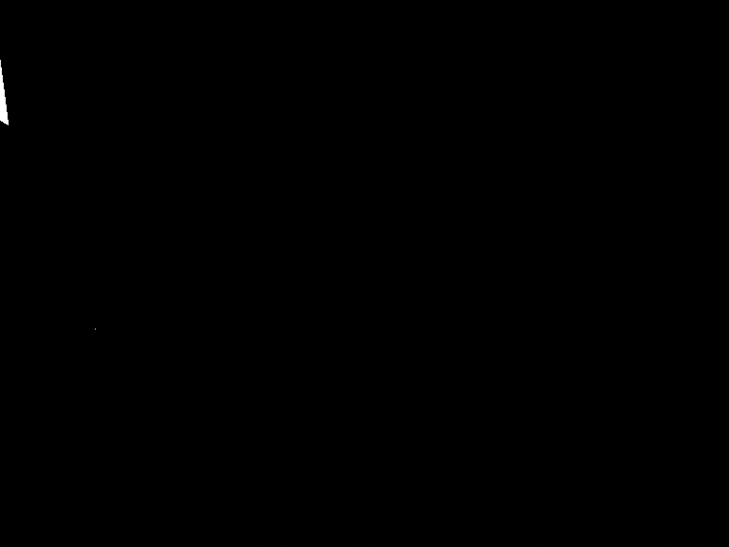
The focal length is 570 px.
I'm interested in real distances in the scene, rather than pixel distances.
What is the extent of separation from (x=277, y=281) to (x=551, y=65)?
1.748 ft

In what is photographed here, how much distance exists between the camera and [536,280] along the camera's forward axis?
2.978 feet

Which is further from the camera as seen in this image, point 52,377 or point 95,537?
point 95,537

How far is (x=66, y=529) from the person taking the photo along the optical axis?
1178 mm

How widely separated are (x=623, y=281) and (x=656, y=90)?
28.3cm

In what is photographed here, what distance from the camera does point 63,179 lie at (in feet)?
3.11

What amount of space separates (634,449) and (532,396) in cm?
19.9

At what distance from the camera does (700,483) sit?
981mm

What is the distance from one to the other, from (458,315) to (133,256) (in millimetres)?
557

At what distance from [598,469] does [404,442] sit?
1.106ft

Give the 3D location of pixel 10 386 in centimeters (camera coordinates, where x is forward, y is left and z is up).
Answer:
(108.7, 67.0, -21.5)

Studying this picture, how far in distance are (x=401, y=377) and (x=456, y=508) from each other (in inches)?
11.07

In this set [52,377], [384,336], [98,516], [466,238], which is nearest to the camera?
[466,238]

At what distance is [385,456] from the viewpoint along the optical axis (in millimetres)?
1037

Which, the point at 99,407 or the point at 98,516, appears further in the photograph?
the point at 98,516

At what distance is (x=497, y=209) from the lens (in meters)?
0.88

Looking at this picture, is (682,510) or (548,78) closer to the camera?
(548,78)

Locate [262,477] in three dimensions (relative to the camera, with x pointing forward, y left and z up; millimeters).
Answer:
(1082, 192, -384)

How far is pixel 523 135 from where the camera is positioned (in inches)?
33.24

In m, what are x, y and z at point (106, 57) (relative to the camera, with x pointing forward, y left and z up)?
(0.881, 0.395, 0.331)

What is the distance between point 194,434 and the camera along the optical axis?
1071 millimetres

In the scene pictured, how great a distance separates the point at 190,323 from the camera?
1.00 metres

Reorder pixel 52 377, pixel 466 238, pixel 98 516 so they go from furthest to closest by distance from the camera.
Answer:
1. pixel 98 516
2. pixel 52 377
3. pixel 466 238
